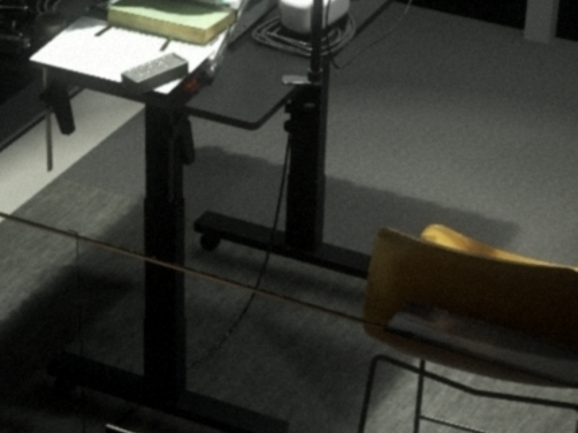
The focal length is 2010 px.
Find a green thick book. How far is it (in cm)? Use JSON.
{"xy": [171, 20], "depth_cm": 385.0}
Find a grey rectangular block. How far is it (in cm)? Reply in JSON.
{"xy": [145, 75], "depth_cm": 369.6}
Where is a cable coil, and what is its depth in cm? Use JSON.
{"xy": [273, 43], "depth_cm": 395.1}
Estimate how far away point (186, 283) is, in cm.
499.3
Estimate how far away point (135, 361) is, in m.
4.715
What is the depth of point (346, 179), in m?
5.410
